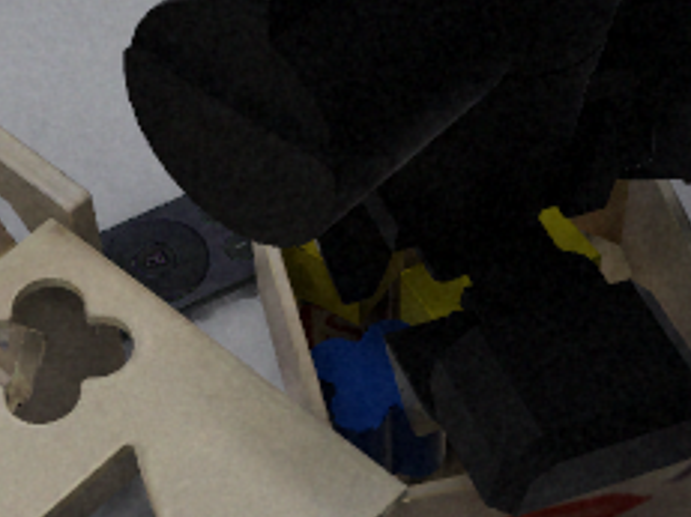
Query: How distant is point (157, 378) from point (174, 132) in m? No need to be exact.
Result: 0.11
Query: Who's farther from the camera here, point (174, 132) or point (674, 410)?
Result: point (674, 410)
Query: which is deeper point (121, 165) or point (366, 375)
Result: point (121, 165)
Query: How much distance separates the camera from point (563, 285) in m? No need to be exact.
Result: 0.48
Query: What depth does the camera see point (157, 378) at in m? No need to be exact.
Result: 0.47
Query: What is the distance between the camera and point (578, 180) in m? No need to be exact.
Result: 0.48
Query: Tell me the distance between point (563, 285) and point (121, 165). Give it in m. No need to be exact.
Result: 0.25
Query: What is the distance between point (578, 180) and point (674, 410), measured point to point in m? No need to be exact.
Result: 0.06
